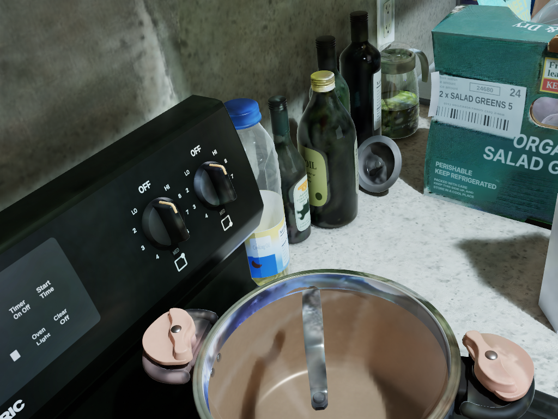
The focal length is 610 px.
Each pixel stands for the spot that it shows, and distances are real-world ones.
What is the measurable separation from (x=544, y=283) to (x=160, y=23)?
1.887 feet

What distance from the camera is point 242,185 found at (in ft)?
2.251

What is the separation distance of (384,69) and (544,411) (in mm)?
702

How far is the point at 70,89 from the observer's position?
626 millimetres

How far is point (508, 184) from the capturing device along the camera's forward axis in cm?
92.5

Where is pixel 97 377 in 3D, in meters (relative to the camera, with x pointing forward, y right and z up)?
(0.574, -0.172, -0.159)

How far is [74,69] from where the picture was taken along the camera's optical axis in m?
0.625

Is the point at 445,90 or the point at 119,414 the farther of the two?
the point at 445,90

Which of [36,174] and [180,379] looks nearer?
[180,379]

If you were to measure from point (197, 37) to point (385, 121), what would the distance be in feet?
1.718

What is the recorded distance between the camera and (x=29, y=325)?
1.614ft

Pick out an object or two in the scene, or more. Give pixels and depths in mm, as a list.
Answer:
- olive oil bottle (325, 170): 918 mm

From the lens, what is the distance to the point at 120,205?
22.05 inches

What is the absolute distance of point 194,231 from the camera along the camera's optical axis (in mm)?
630

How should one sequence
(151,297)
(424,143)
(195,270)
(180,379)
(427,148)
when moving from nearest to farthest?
(180,379)
(151,297)
(195,270)
(427,148)
(424,143)

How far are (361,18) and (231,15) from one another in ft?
0.955

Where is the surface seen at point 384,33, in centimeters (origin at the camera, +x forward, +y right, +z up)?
(119.2, 20.9, 34.7)

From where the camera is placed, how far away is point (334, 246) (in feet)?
3.112
